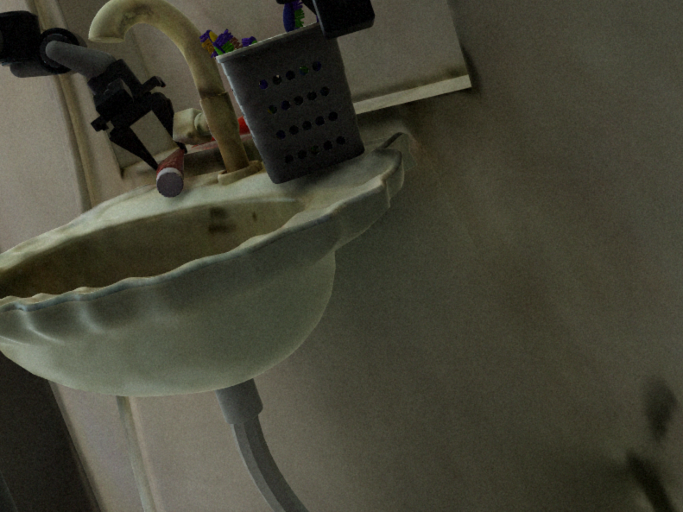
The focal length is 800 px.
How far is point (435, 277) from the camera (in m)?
0.857
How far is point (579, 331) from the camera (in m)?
0.771
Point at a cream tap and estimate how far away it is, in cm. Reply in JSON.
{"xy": [176, 28], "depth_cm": 86.2}
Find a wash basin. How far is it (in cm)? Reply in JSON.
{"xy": [243, 213], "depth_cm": 85.6}
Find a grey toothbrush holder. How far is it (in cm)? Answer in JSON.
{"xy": [243, 80], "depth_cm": 73.3}
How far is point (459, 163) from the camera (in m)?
0.791
